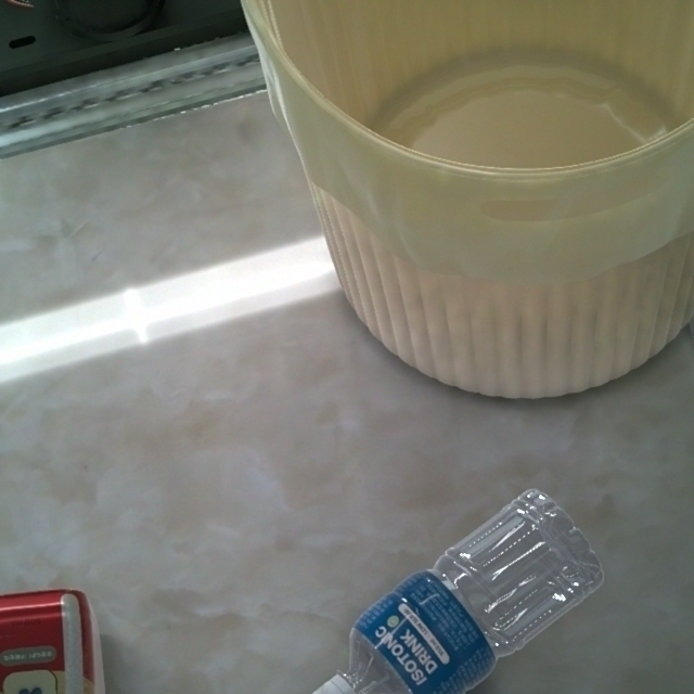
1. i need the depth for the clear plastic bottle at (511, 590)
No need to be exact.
approx. 139 cm
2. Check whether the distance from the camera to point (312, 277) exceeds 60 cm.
yes
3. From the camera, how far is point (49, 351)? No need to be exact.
approx. 152 cm
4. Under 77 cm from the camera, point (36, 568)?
no
